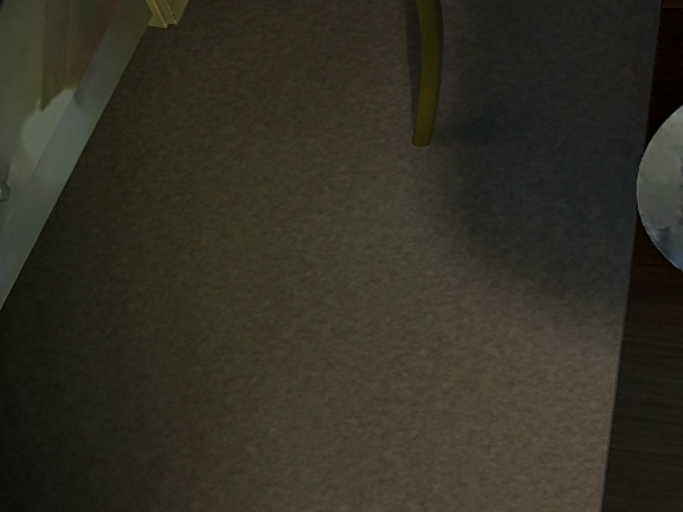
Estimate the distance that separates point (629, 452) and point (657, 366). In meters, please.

0.08 metres

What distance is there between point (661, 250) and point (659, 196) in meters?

0.06 metres

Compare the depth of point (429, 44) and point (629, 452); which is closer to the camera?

point (629, 452)

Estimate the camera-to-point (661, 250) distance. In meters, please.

1.44 metres

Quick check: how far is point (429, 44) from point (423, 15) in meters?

0.06 metres

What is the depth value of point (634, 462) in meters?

1.38 metres

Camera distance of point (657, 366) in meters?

1.42 metres

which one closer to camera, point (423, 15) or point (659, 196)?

point (659, 196)

